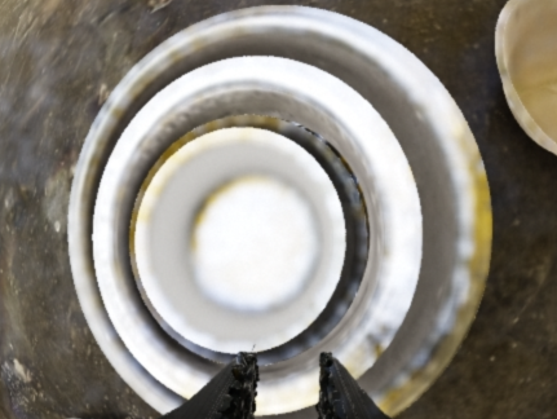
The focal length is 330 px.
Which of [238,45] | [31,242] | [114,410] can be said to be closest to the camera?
[238,45]

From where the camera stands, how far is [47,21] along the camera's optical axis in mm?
348

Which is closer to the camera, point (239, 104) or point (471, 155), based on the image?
point (471, 155)

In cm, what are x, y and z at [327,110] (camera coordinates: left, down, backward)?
(-2.2, -4.3, -14.1)

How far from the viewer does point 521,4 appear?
0.130 m

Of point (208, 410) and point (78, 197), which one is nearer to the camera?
point (208, 410)

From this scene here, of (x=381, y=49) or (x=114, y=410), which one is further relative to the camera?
(x=114, y=410)

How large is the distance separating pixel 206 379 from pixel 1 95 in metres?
0.519

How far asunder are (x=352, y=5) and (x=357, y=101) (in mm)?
123

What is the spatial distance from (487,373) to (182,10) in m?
0.367

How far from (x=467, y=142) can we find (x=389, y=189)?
3.7 cm

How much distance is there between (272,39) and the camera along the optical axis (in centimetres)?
15.2

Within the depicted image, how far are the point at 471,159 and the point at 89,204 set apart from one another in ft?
0.663

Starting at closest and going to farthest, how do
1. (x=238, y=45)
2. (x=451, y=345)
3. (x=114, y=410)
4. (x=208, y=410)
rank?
(x=208, y=410) < (x=451, y=345) < (x=238, y=45) < (x=114, y=410)

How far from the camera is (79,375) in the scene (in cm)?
27.4

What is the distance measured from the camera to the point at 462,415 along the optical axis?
6.55 inches

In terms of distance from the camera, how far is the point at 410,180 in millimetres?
126

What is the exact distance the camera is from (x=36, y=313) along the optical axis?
0.301 metres

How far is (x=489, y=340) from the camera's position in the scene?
6.52 inches

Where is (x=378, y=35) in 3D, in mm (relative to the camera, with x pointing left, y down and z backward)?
(-43, -75, -127)

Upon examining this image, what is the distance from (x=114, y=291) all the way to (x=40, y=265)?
0.212 meters

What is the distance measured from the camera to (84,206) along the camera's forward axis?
180 mm

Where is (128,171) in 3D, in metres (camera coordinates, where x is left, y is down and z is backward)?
(0.086, -0.020, -0.177)
